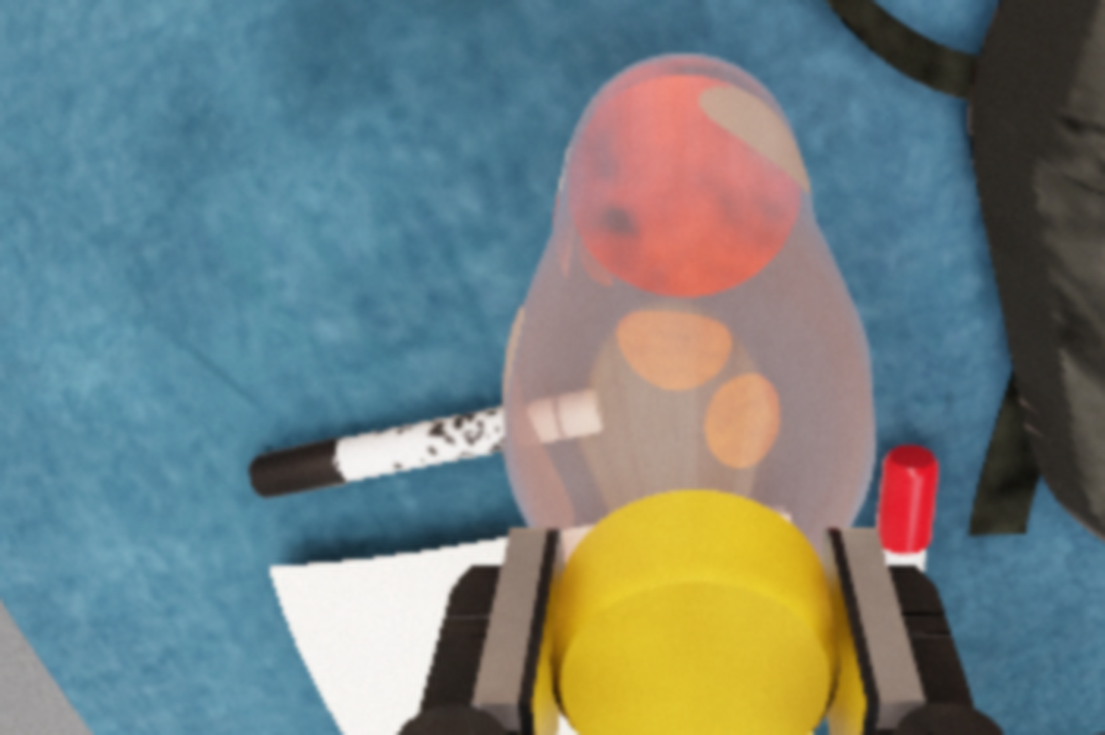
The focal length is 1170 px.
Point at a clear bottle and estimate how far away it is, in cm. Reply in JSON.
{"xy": [692, 409], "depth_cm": 15.9}
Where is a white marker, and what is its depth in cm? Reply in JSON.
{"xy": [346, 466], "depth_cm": 43.7}
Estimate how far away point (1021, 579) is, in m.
0.49
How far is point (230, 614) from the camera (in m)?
0.49
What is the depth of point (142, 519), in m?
0.47
